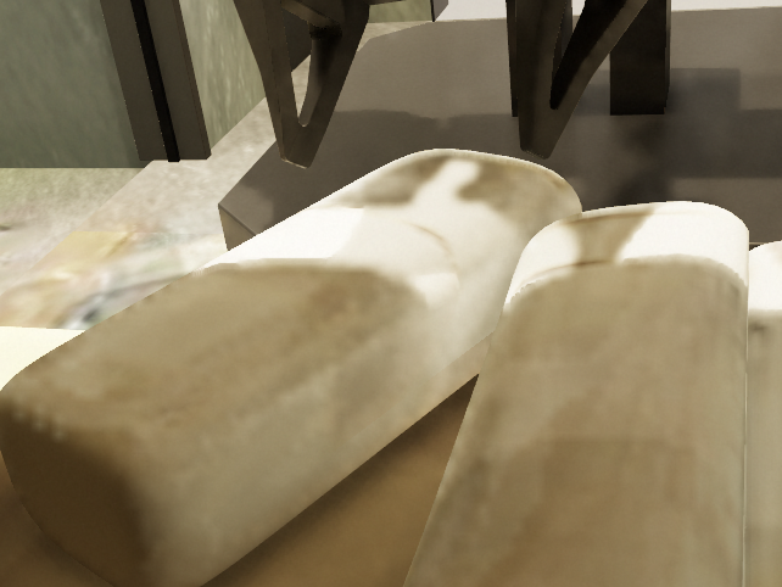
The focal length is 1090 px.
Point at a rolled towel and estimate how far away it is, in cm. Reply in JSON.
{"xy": [212, 421], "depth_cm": 30.7}
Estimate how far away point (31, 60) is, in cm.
180.7
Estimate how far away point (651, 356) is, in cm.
28.7
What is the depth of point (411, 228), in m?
0.38
